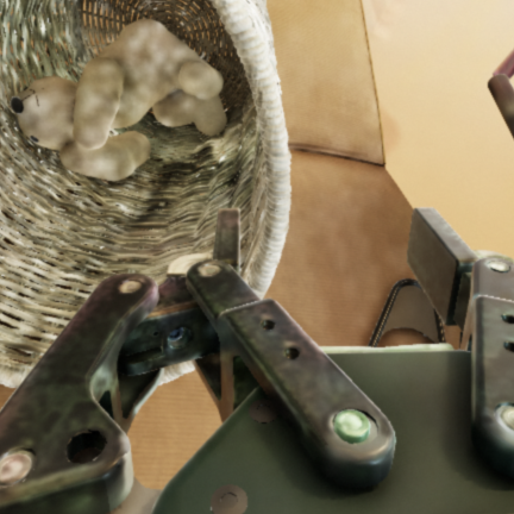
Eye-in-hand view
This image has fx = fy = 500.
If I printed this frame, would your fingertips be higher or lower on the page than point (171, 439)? Higher.
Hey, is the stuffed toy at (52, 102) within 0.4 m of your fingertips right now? Yes.
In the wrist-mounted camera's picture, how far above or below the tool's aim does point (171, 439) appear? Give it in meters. Down by 0.182 m.
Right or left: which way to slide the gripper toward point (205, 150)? Left.
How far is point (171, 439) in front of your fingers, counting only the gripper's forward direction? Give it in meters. 0.078 m.
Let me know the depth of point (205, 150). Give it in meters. 0.437 m.
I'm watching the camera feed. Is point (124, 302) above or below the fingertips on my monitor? Below.
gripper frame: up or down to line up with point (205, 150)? Down.
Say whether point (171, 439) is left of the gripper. Yes.
